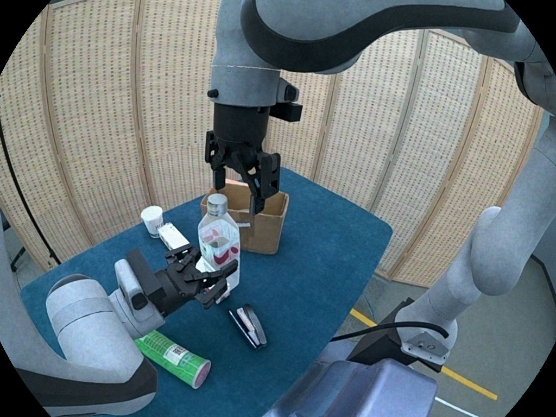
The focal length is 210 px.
[INFO] the surface at (x=305, y=6) or the green snack can seen at (x=150, y=345) nearer camera: The surface at (x=305, y=6)
[INFO] estimated depth of the surface at (x=90, y=99): 66.0 cm
[INFO] measured depth of the white paper cup seen at (x=155, y=213): 62.9 cm
